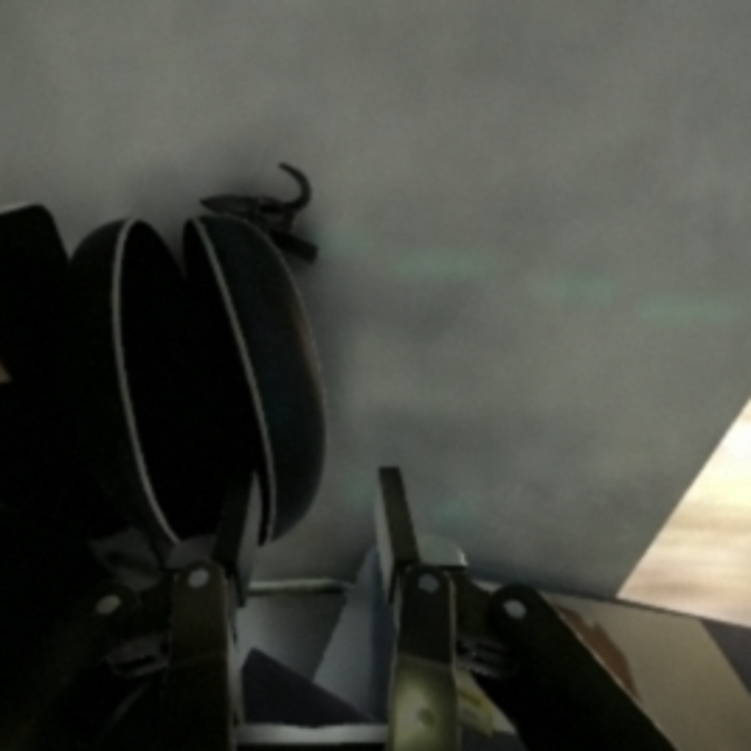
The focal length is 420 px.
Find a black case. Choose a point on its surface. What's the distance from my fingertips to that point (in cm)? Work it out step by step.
Where the fingertips would meet: at (317, 489), depth ≈ 14.4 cm
Black case: at (158, 392), depth ≈ 19.1 cm
Forward = object depth − fingertip depth = 19.1 − 14.4 = 4.7 cm
Right of the fingertips ≈ -7.3 cm
Down from the fingertips ≈ -3.4 cm
Straight-line distance = √(forward² + right² + down²) = √(4.7² + (-7.3)² + (-3.4)²) = 9.3 cm
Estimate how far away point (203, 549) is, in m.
0.11
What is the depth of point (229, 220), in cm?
13.3
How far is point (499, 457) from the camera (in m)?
0.21
